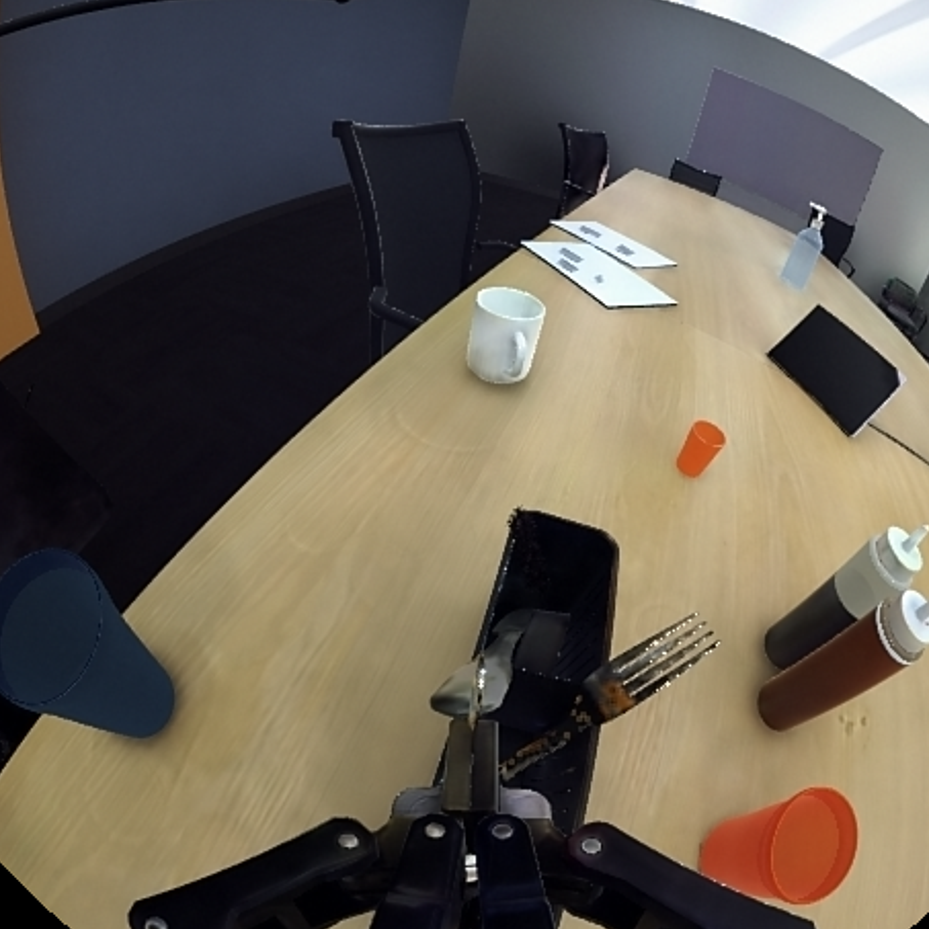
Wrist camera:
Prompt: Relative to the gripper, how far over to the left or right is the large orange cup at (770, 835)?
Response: 5.9 in to the right

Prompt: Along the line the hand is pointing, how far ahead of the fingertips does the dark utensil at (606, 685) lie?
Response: 2.0 in

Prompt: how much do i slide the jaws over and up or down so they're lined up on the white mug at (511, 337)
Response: 1.1 in to the right and 6.1 in up

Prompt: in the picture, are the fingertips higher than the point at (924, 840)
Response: yes

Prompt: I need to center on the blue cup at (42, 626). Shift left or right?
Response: left

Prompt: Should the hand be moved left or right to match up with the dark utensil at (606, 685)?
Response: right

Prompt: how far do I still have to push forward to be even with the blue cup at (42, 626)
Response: 1.3 in

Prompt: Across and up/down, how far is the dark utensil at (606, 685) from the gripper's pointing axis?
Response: 2.1 in to the right and 0.8 in down

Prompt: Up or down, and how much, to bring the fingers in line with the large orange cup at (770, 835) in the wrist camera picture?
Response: 4.8 in down

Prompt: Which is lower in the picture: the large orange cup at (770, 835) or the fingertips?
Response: the large orange cup at (770, 835)

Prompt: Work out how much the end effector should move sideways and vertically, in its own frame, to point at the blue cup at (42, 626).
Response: 9.8 in to the left and 0.9 in down

